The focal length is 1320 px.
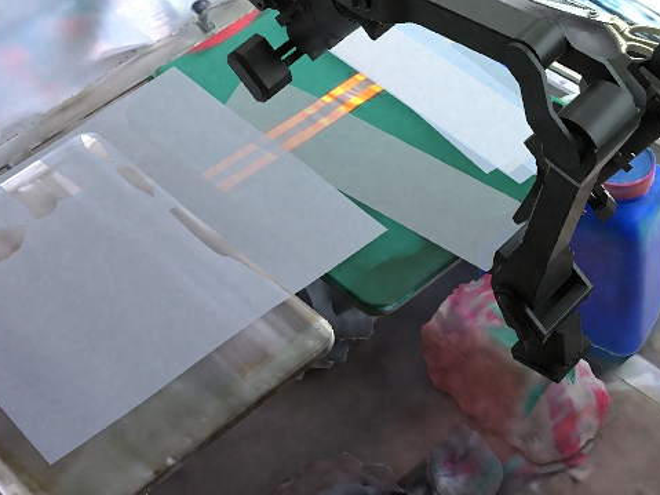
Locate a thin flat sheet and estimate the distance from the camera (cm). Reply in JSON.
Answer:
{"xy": [440, 208], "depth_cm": 161.8}

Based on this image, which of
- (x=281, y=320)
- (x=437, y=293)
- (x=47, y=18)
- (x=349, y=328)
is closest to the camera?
(x=281, y=320)

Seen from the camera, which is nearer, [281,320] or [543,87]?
[543,87]

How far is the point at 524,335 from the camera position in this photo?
1373mm

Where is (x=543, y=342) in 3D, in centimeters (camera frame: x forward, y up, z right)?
(136.8, -9.9, 22.2)

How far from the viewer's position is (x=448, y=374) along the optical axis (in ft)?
7.716

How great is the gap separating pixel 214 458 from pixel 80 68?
0.825 meters

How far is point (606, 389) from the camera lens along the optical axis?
237.5 centimetres

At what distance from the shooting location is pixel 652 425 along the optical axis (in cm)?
230.7

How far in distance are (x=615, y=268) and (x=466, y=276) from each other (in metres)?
0.442

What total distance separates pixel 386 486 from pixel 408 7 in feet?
3.980

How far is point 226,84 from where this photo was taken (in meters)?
1.875

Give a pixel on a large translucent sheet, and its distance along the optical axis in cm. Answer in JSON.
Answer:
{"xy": [101, 309], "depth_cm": 161.1}

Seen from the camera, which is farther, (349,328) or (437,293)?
(437,293)

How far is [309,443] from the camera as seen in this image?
2.400 metres

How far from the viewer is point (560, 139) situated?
1132mm

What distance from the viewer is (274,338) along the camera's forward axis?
1535mm

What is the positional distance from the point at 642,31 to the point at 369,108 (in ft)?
1.269

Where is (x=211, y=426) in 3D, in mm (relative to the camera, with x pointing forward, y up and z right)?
(1462, -198, -131)
